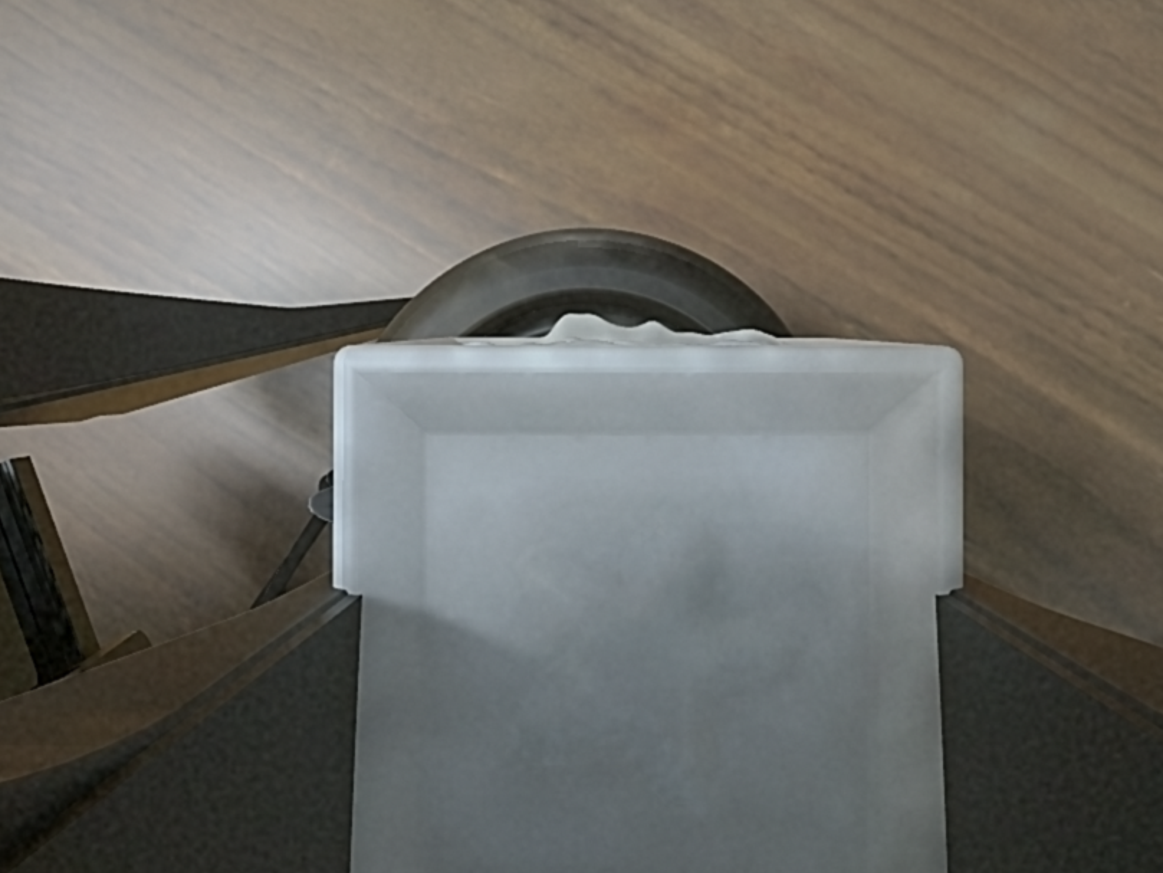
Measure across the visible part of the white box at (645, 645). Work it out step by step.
True size ≈ 4.8 cm
Opposite edges: (359, 645), (937, 645)
Size in the image = 937 − 359 = 578 px
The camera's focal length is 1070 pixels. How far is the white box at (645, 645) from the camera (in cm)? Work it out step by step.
Depth = focal length × true size ÷ size in the image = 1070 × 4.8 ÷ 578 = 8.9 cm
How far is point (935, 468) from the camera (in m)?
0.09
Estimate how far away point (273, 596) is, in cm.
25.4
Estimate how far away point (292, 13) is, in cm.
26.9
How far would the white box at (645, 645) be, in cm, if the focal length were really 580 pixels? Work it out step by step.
Depth = focal length × true size ÷ size in the image = 580 × 4.8 ÷ 578 = 4.8 cm
